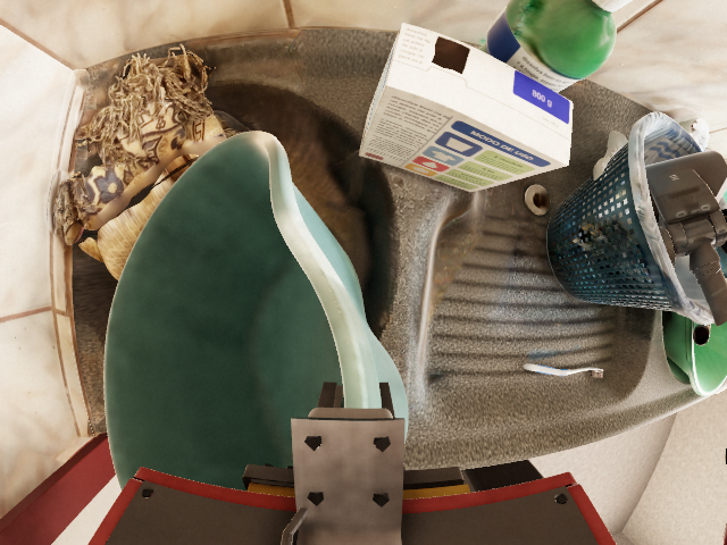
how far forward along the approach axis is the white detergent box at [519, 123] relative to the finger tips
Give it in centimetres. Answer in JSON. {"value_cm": 7.1}
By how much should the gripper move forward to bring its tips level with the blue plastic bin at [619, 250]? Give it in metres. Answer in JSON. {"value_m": 0.147}
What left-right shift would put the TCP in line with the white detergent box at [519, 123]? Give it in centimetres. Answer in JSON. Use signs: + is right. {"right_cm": 11.0}
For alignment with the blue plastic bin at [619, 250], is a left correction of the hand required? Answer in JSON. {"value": false}
